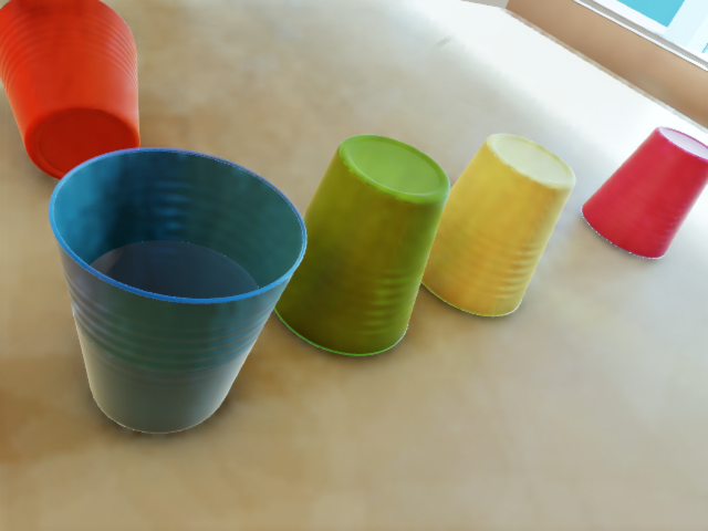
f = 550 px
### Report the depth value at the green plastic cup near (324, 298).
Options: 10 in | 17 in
10 in

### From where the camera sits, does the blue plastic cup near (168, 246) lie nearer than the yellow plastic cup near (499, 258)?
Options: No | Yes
Yes

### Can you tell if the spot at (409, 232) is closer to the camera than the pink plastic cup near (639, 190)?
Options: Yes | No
Yes

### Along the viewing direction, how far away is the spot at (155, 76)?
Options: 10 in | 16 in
16 in

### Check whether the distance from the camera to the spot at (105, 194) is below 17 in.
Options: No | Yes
Yes

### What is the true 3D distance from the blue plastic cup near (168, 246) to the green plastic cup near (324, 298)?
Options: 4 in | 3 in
3 in

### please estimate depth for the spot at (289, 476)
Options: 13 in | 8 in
8 in

